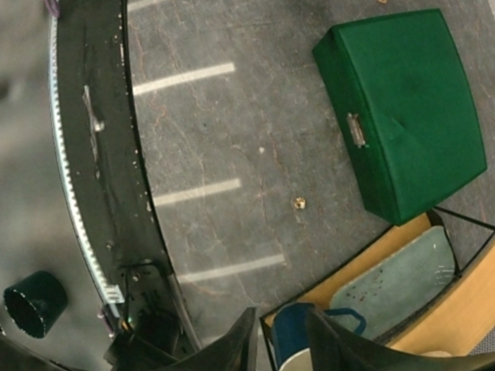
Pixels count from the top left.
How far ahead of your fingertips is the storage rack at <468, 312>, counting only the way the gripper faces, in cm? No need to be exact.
The storage rack at <468, 312> is 4 cm ahead.
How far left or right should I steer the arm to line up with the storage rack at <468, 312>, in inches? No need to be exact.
Estimate: 8 in to the right.
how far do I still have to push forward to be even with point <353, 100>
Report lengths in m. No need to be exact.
It's 0.20 m.
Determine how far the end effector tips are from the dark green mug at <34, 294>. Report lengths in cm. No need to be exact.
My estimate: 38 cm.
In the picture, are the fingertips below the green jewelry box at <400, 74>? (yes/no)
Yes.
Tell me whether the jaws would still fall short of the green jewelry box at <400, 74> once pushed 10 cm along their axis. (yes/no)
Yes.
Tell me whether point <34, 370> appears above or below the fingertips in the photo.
In the photo, point <34, 370> is below the fingertips.
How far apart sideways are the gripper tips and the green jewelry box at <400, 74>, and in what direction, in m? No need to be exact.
0.13 m to the right, more or less.
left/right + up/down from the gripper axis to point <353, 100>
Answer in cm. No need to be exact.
It's 8 cm to the right and 5 cm up in the gripper's frame.
